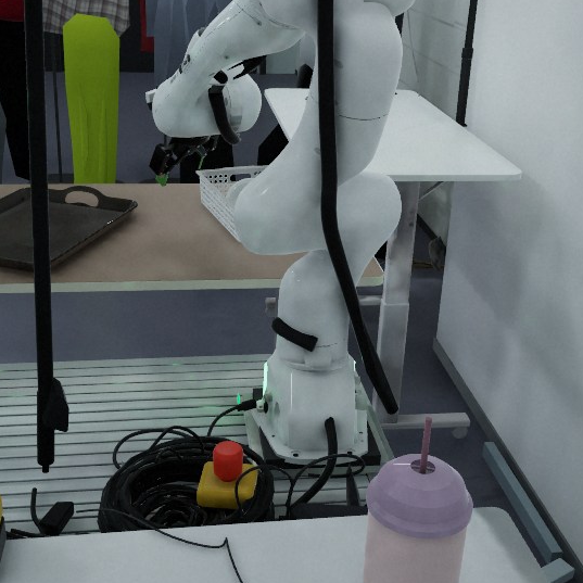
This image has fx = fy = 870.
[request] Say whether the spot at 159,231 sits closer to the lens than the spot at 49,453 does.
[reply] no
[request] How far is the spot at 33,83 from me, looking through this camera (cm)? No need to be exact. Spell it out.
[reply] one hundred one centimetres
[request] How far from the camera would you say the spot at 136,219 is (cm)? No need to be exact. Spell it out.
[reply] one hundred eighty-five centimetres
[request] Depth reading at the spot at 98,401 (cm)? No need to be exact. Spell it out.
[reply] one hundred forty-five centimetres
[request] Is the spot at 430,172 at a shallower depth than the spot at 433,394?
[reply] yes
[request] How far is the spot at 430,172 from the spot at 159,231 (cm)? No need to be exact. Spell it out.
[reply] eighty-two centimetres
